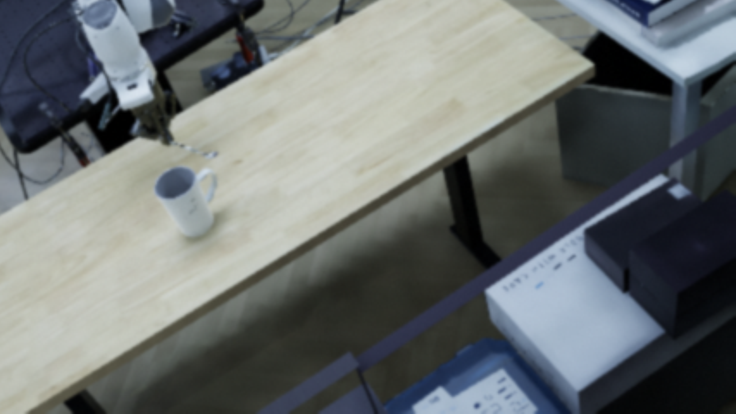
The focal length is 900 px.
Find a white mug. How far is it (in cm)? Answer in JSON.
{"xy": [171, 185], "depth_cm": 175.4}
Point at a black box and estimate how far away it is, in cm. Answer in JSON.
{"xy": [685, 276], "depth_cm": 142.9}
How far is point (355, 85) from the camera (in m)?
1.950
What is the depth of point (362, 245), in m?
2.503
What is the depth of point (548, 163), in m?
2.528
